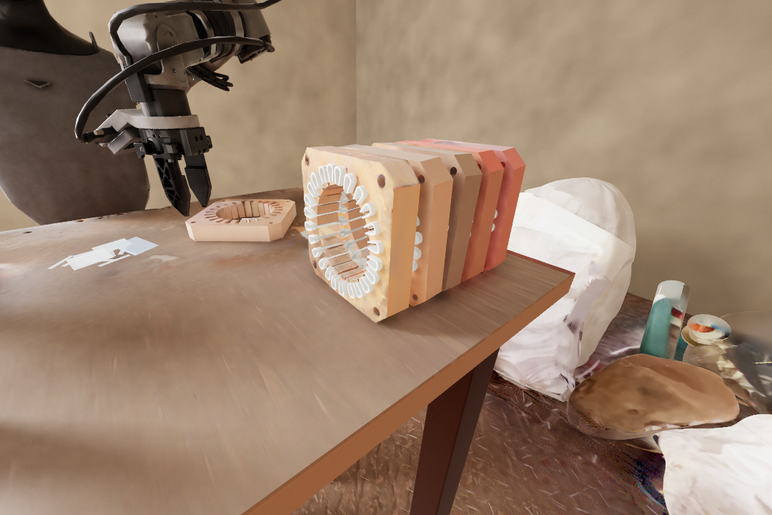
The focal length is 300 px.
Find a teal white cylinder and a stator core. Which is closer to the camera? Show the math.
Teal white cylinder: pixel (665, 320), depth ≈ 122.5 cm
Stator core: pixel (327, 167), depth ≈ 24.0 cm
Depths: 24.0 < 122.5
Closer to the camera: stator core
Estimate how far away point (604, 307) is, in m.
1.22
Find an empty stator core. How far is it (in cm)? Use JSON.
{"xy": [276, 221], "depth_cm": 41.6}
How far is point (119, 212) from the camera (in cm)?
55.1
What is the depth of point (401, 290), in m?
0.24
